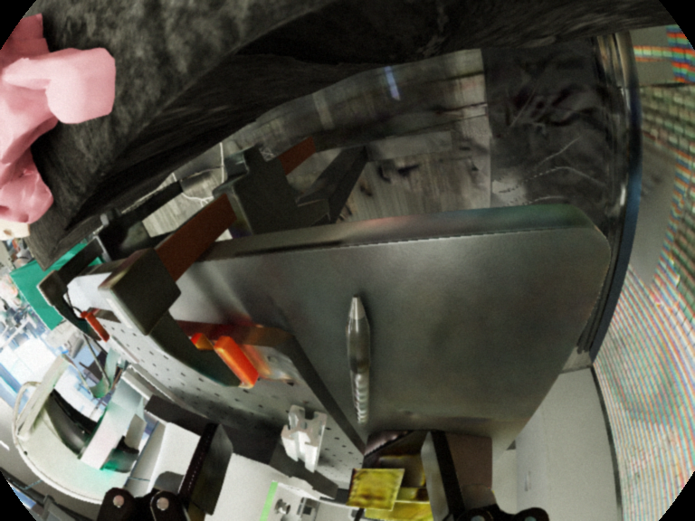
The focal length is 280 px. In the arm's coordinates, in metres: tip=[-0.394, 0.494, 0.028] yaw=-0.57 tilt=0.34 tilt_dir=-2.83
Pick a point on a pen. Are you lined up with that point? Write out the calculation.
Pen: pixel (360, 353)
Where the gripper would land: (345, 352)
Offset right in the picture ~ 0.010 m
Offset up in the picture ~ 0.018 m
Picture right, in the arm's axes = (cos(yaw), sin(yaw)) = (cos(-0.57), sin(-0.57)) = (0.842, -0.540)
Picture up, in the arm's axes = (-sin(yaw), cos(yaw)) = (0.540, 0.842)
Move = offset right * picture right + offset up * picture up = 0.010 * (0.842, -0.540) + 0.018 * (0.540, 0.842) = (0.018, 0.010) m
Target = tip + move = (-0.394, 0.494) + (0.018, 0.010) = (-0.376, 0.504) m
Distance to move = sqrt(0.018**2 + 0.010**2) = 0.021 m
Lined up (within 0.02 m)? 0.021 >= 0.02, so no
